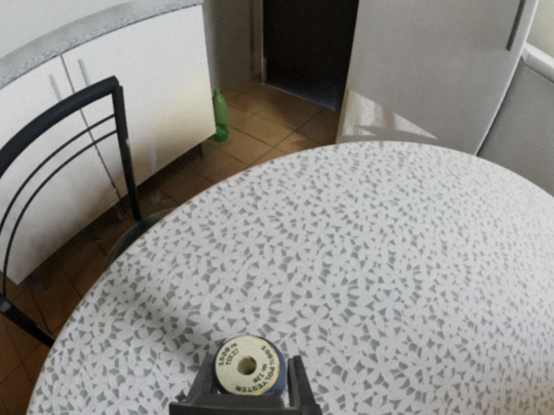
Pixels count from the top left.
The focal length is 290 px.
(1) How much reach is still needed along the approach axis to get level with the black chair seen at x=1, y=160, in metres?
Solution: roughly 0.165 m
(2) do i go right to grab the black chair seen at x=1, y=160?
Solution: nope
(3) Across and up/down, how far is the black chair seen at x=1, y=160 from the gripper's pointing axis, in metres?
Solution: 0.379 m to the left; 0.158 m up
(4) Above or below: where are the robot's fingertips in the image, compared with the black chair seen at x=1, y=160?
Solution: below
